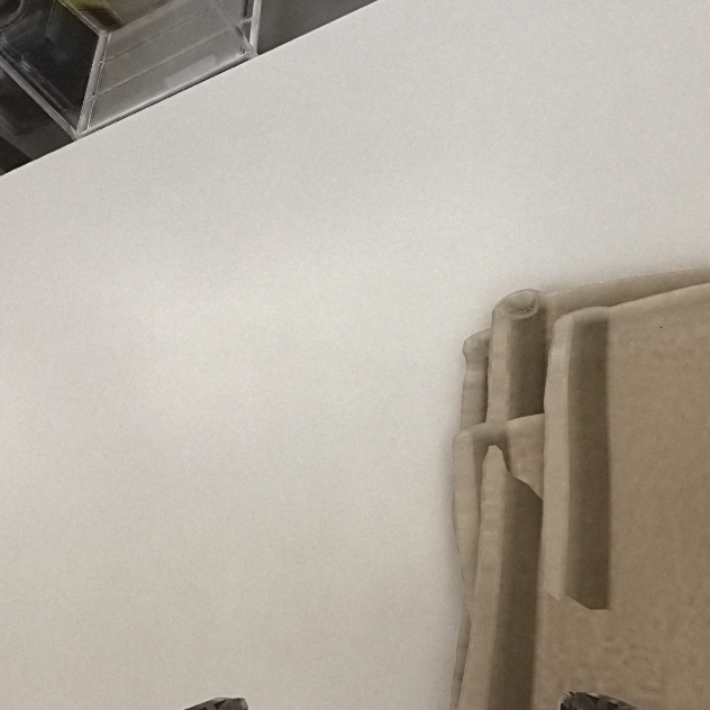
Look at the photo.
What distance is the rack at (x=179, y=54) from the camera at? Roughly 1.89 m
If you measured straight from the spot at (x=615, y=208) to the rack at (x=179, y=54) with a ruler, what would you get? Roughly 1.84 m
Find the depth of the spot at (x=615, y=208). Roughly 0.26 m
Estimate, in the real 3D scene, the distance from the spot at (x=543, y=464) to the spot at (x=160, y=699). Roughly 0.15 m
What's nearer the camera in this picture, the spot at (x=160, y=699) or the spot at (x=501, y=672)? The spot at (x=501, y=672)
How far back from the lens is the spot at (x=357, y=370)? Roughly 0.28 m
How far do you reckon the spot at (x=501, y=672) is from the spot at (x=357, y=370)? Roughly 0.12 m
